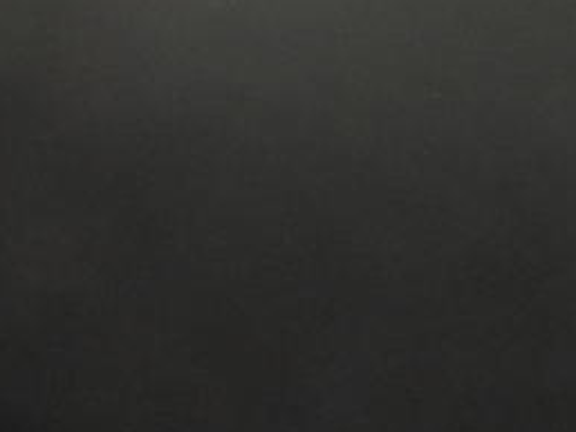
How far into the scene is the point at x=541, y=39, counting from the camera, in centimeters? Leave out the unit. 37.1
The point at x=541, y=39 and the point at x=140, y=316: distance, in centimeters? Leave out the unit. 9.6
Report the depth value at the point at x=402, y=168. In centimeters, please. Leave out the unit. 36.0
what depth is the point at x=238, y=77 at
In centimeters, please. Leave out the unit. 37.8
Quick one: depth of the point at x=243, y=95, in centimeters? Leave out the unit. 37.6
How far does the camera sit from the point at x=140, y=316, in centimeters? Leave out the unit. 35.2
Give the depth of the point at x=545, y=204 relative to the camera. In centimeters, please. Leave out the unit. 35.0
